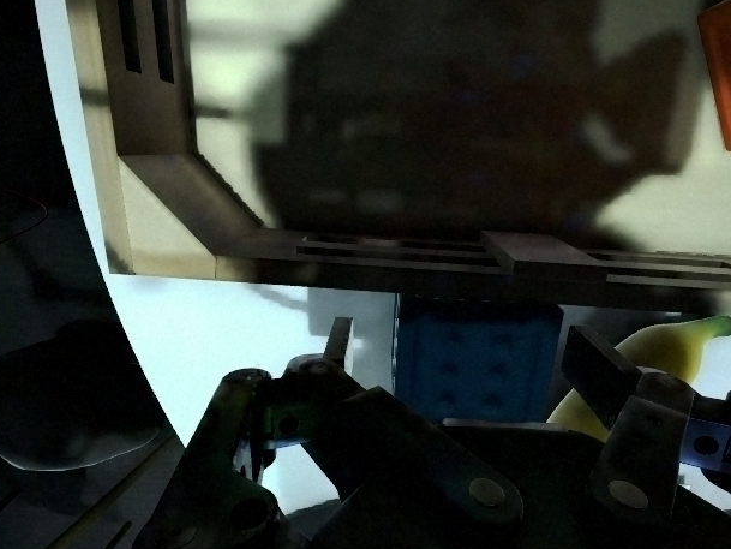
1. what depth is the point at 101,322 at
[A] 61.0 centimetres
[B] 103.7 centimetres
[C] 176.4 centimetres
B
2. Estimate how far from the lens the point at 450,485 is.
[A] 3.5 centimetres
[B] 13.3 centimetres
[C] 6.9 centimetres
[D] 25.9 centimetres
C
3. Give the depth of the point at 174,273 relative to the camera.
[A] 7.5 centimetres
[B] 23.1 centimetres
[C] 13.2 centimetres
C
4. Can you tell how far the point at 415,320 is from the camera?
[A] 13.1 centimetres
[B] 6.7 centimetres
[C] 50.0 centimetres
[D] 25.6 centimetres
A
5. I'm checking: the point at 150,477 further than 80 centimetres from the camera?
[A] Yes
[B] No
A
6. Give me the depth of the point at 707,509.
[A] 23.8 centimetres
[B] 13.1 centimetres
[C] 7.2 centimetres
[D] 43.3 centimetres
C
7. Give the depth of the point at 712,407 relative to the camera.
[A] 6.9 centimetres
[B] 10.6 centimetres
B
8. Taking depth into account, what's the distance between the point at 101,322 and the point at 450,485?
[A] 55.9 centimetres
[B] 121.1 centimetres
B
